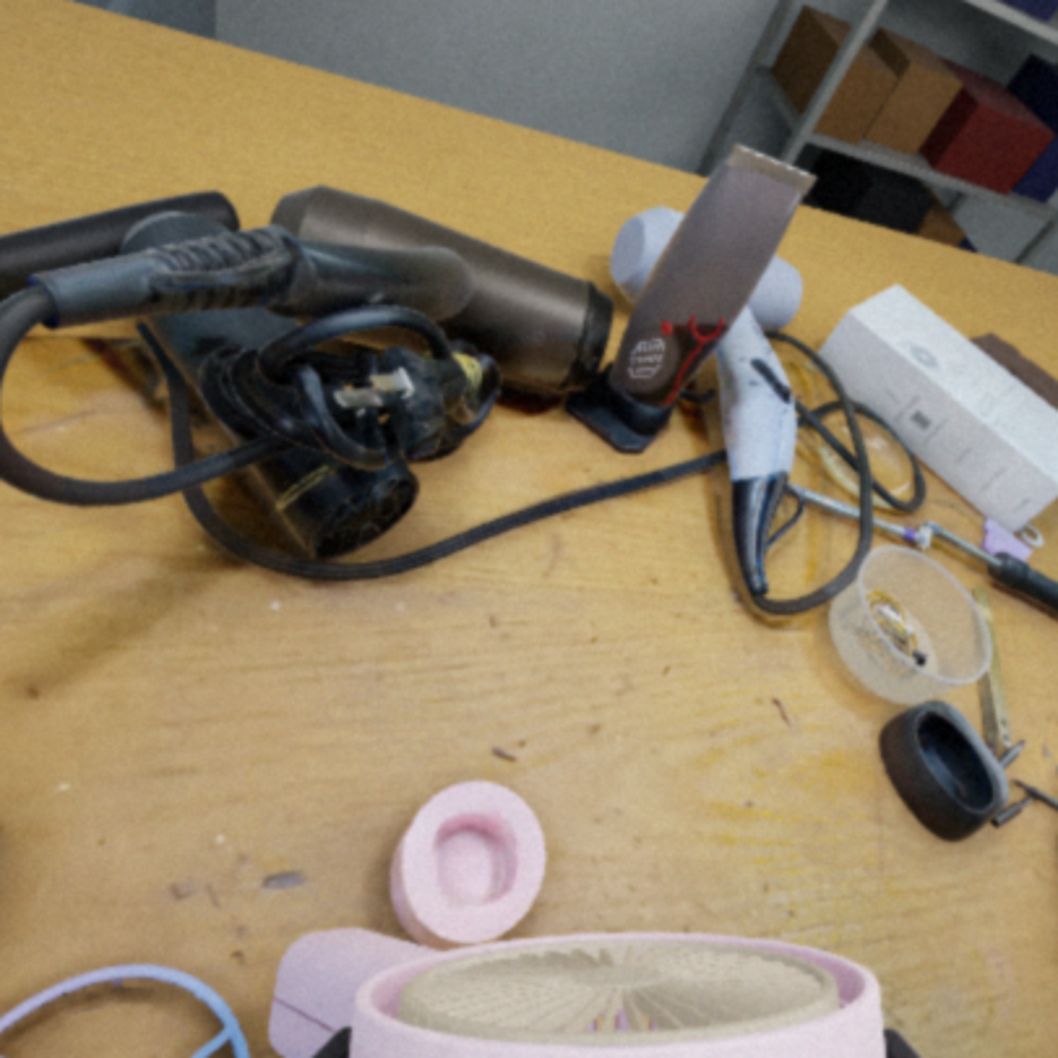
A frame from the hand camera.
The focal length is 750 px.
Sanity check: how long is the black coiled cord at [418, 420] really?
It's about 119 mm long.
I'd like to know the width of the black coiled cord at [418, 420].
About 46 mm.
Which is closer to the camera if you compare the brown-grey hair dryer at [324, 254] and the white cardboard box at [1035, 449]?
The brown-grey hair dryer, it seems.
